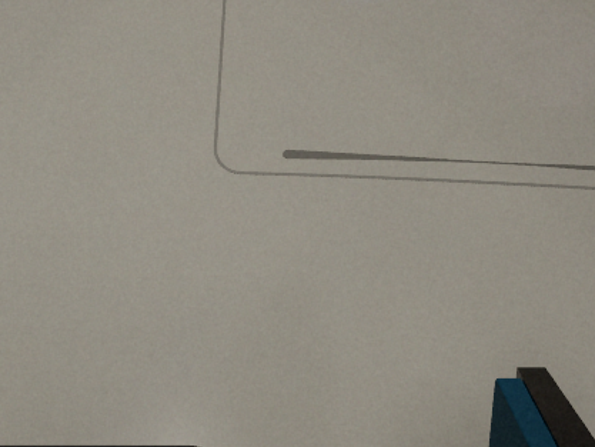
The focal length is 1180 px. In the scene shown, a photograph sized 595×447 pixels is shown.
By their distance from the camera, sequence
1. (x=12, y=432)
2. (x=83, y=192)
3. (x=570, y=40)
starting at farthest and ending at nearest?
(x=570, y=40), (x=83, y=192), (x=12, y=432)

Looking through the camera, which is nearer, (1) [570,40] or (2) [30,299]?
(2) [30,299]

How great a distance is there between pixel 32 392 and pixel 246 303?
0.141 ft

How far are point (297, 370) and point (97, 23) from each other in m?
0.09

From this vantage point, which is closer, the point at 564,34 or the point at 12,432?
the point at 12,432

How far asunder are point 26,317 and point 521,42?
11.8 cm

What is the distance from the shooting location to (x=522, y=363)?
219 millimetres

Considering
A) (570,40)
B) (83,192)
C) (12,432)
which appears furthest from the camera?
(570,40)

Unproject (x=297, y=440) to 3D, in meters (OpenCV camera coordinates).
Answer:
(0.000, 0.039, 0.210)

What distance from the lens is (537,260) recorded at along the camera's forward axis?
0.753ft

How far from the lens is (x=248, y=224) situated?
23.0 cm

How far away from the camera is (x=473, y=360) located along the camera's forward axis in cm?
21.9

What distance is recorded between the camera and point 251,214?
231 mm

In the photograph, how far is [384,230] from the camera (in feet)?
0.76

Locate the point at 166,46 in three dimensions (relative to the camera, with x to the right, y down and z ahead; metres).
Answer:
(-0.028, -0.038, 0.250)

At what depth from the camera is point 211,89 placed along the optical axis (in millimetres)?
245

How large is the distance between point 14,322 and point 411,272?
0.250 ft

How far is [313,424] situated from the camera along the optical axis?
0.21 meters

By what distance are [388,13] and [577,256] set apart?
66 millimetres

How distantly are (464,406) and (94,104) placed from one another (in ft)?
0.32

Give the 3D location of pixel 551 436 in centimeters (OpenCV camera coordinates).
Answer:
(2.9, 2.4, 13.6)

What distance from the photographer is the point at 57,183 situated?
23.5 cm

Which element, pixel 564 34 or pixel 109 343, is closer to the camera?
pixel 109 343
